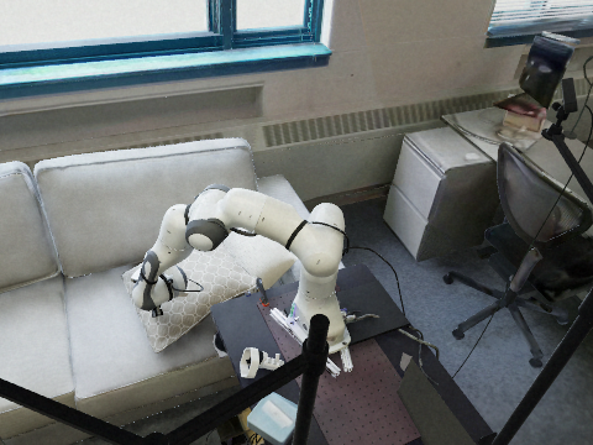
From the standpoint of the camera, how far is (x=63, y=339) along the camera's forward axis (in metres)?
1.975

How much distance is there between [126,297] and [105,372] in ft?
1.212

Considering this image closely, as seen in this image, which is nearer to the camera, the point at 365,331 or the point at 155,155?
the point at 365,331

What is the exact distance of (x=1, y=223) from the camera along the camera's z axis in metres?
2.030

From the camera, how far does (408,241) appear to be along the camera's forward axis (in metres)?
3.015

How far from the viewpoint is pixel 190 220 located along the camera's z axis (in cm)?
140.0

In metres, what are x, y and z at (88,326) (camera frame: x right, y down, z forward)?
(-0.816, 0.409, 2.019)

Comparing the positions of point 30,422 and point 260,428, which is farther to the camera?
point 30,422

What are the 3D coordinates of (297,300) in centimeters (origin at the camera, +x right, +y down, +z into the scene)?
(0.2, 24.2, 157.7)

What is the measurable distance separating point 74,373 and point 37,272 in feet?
1.791

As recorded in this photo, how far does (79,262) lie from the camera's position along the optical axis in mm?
2208

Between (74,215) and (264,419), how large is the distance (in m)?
1.252

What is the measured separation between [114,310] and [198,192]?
61.6cm

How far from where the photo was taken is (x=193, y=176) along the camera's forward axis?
2283 mm

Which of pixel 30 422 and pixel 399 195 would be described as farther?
pixel 399 195

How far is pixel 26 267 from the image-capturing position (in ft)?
7.015

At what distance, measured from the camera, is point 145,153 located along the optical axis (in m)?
2.230
